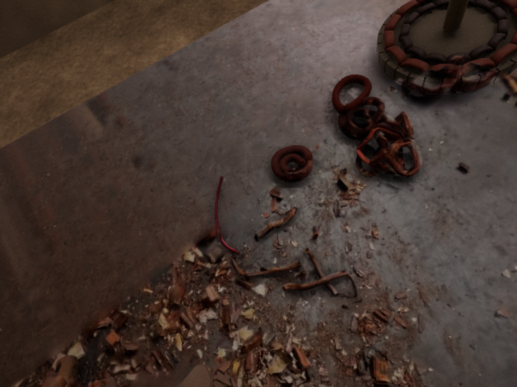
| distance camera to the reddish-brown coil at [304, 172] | 12 in. |
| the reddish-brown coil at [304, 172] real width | 2 in. |
